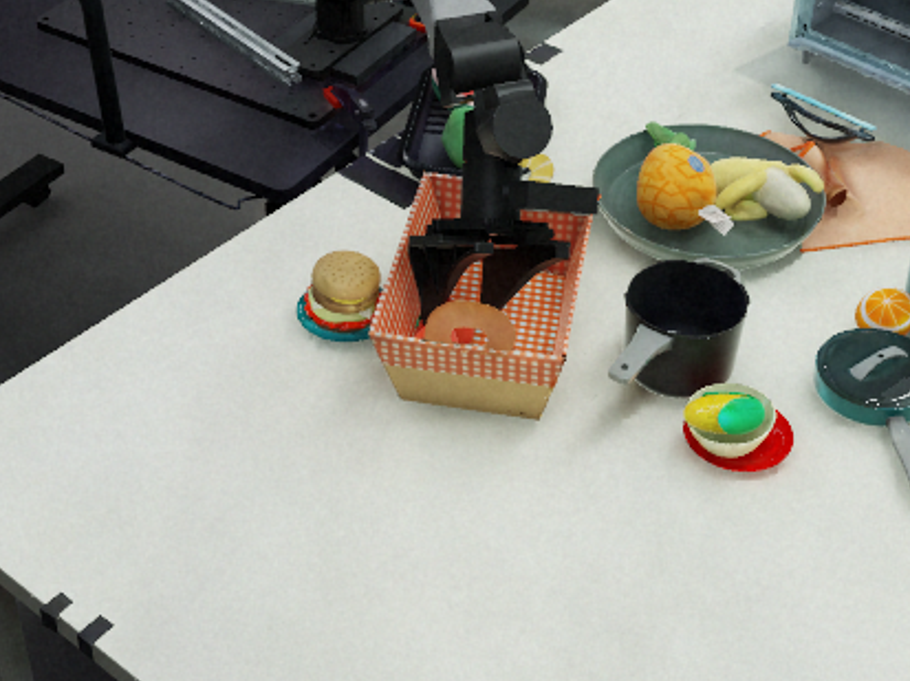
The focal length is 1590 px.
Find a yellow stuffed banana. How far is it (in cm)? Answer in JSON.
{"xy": [734, 184], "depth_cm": 170.7}
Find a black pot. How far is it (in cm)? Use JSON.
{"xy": [675, 300], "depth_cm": 157.3}
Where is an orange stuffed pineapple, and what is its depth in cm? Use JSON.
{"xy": [664, 199], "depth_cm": 167.1}
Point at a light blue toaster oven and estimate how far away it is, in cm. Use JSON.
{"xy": [882, 47], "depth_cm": 194.5}
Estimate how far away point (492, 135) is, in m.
1.427
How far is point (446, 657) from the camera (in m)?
1.273
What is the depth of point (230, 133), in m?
1.928
